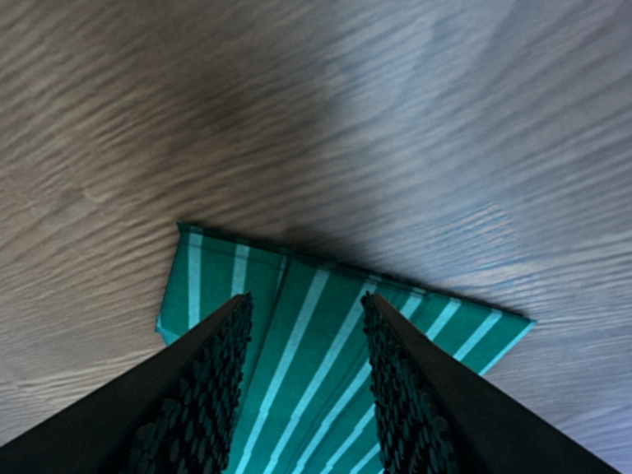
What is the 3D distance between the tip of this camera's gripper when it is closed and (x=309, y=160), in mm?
72

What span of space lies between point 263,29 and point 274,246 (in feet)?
0.319

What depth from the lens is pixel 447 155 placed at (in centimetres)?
12.5

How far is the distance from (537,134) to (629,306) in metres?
0.128

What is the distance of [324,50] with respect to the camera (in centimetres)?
10.8

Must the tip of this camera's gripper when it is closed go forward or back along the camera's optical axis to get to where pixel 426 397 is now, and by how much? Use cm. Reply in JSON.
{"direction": "back", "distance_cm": 5.1}

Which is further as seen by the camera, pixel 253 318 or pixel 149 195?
pixel 253 318

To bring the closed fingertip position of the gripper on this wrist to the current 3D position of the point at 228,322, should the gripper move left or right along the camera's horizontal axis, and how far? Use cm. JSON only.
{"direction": "left", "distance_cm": 2.0}

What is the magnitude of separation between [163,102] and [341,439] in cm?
28.0

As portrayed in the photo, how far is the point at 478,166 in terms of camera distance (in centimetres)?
12.6

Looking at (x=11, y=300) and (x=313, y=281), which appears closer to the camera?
(x=313, y=281)

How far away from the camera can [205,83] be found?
0.384 ft

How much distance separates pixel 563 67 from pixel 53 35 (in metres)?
0.203

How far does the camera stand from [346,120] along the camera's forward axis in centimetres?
12.1

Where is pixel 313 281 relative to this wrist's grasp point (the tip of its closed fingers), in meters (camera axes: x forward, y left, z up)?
(0.047, -0.001, 0.004)

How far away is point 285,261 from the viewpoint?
15.0 centimetres

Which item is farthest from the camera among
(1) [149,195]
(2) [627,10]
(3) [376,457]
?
(3) [376,457]

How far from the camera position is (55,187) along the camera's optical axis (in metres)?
0.147

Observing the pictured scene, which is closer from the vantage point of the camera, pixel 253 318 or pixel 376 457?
pixel 253 318

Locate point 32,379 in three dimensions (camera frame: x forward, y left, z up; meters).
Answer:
(0.245, 0.253, -0.127)

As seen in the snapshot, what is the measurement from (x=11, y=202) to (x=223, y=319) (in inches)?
6.84

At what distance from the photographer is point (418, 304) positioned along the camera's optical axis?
147 millimetres

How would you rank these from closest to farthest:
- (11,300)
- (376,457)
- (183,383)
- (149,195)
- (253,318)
(183,383) < (149,195) < (253,318) < (11,300) < (376,457)

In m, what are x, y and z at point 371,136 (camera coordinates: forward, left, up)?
(0.123, -0.025, 0.045)

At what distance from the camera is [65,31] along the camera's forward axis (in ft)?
0.365

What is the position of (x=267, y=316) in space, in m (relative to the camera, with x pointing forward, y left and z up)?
(0.171, 0.031, -0.049)

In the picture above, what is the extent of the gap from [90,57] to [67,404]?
1.024ft
